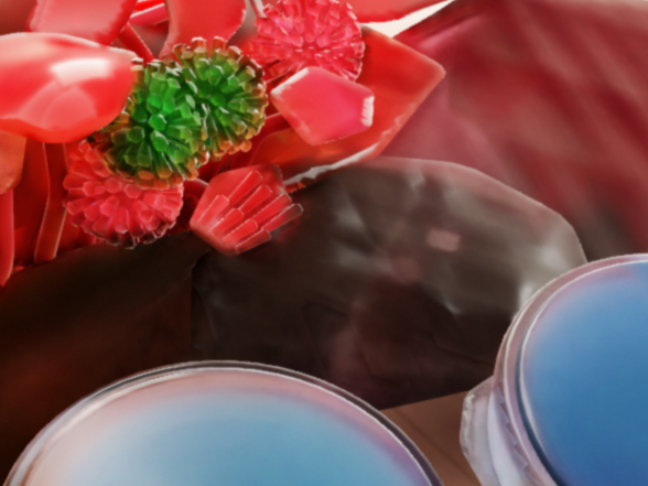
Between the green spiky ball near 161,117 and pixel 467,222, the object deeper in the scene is pixel 467,222.
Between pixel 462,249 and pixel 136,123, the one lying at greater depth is pixel 462,249.
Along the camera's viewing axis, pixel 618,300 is 815 mm out.
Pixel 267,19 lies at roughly 1081 mm from the camera.
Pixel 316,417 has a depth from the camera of 799 mm.
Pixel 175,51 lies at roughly 882 mm from the camera.
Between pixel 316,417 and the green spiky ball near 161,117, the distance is 193 mm.
